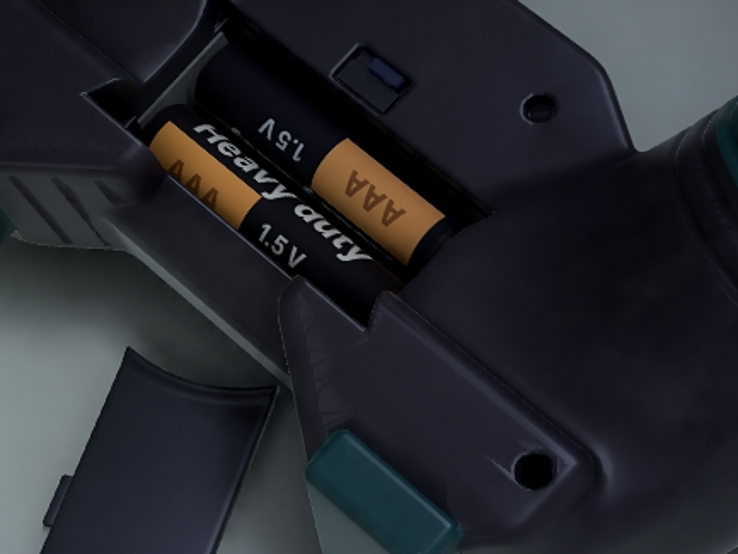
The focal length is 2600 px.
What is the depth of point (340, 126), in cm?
33.9
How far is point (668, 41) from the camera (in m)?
0.383
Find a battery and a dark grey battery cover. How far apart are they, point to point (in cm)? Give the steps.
Battery: at (232, 79), depth ≈ 34.4 cm
Dark grey battery cover: at (135, 459), depth ≈ 34.8 cm
Gap across the image ≈ 5.2 cm
Depth gap = 34.8 − 34.4 = 0.4 cm
Distance = √(gap across the image² + depth gap²) = √(5.2² + 0.4²) = 5.2 cm
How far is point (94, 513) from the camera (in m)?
0.344
